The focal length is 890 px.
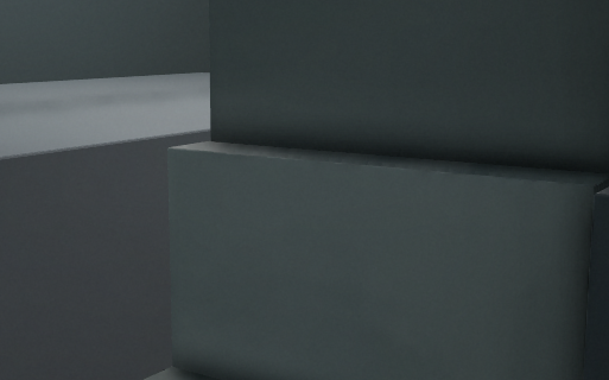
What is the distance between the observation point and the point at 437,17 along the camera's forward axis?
0.539ft

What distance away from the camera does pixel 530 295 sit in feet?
0.486

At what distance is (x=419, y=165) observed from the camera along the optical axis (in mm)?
161

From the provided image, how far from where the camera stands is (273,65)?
0.610 feet

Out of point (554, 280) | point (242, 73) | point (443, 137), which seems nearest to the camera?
point (554, 280)

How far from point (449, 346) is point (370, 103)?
0.161 ft

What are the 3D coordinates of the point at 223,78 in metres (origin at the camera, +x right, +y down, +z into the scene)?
(-0.018, -0.024, 0.194)

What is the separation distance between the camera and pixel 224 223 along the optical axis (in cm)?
18.2

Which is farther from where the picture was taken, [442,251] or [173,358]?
[173,358]

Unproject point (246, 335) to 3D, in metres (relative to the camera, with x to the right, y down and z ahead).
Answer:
(-0.012, 0.030, 0.183)

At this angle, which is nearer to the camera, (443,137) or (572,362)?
(572,362)

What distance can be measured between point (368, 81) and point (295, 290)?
0.043 metres

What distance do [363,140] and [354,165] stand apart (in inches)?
0.57

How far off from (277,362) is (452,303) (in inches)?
1.66

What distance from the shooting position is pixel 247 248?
0.590 feet

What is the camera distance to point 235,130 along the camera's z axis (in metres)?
0.194

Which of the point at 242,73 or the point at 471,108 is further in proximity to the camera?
the point at 242,73

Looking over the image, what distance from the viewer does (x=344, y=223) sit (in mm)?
166

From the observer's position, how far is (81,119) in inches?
52.74

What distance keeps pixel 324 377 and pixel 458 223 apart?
43 mm

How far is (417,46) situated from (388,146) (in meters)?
0.020

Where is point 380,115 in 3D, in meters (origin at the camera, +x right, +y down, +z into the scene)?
(0.015, -0.014, 0.174)

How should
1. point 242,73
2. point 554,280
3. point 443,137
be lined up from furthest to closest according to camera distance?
point 242,73 → point 443,137 → point 554,280
